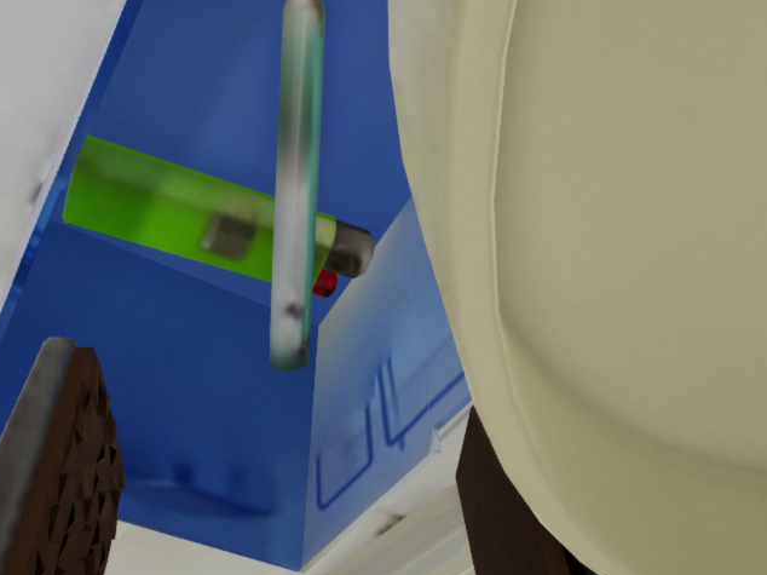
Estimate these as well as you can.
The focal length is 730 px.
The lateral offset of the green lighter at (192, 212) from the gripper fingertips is 2.6 centimetres to the left.
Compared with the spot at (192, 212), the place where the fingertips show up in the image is lower.
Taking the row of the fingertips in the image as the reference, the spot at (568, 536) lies below it.
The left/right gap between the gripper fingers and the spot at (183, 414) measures 2.8 centimetres to the left.
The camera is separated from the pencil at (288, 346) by 19.9 centimetres.
